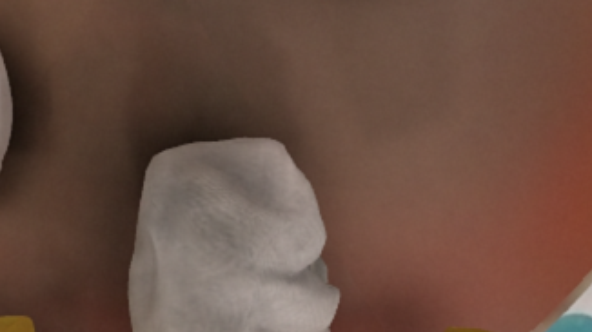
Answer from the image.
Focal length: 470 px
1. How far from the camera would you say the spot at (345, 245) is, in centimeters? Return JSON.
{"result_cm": 13.1}
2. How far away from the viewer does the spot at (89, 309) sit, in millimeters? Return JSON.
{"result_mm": 122}
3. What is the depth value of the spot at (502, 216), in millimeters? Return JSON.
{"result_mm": 137}
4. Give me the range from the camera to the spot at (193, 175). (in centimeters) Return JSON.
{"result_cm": 9.3}
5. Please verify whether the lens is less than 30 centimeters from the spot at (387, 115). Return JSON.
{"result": true}
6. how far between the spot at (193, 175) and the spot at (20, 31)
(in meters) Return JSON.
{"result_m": 0.067}
